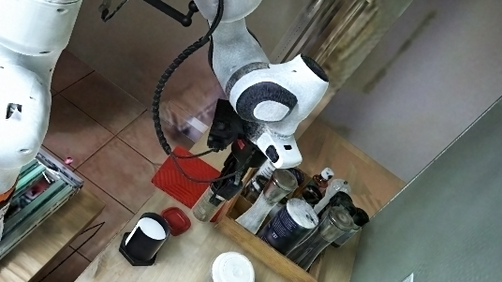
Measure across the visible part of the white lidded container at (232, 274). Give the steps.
Real span: about 9.0 cm
Edge pixels: (212, 274), (254, 274)
Span in pixels = 254 - 212 = 42 px
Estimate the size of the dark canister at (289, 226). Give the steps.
Real span: about 13.1 cm
Edge pixels: (271, 246), (309, 205)
Span in pixels = sqrt((309 - 271)^2 + (246 - 205)^2) = 56 px
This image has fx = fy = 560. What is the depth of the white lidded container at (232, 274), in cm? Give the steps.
Depth = focal length * real span / span in pixels = 560 * 9.0 / 42 = 120.0 cm
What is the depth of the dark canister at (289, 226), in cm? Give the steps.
Depth = focal length * real span / span in pixels = 560 * 13.1 / 56 = 131.0 cm
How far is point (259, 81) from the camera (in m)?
0.92
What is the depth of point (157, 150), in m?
2.87
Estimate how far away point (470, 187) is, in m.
1.16
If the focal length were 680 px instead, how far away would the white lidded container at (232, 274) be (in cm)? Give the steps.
Depth = focal length * real span / span in pixels = 680 * 9.0 / 42 = 145.7 cm
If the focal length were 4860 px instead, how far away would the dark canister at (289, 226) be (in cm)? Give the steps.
Depth = focal length * real span / span in pixels = 4860 * 13.1 / 56 = 1136.9 cm
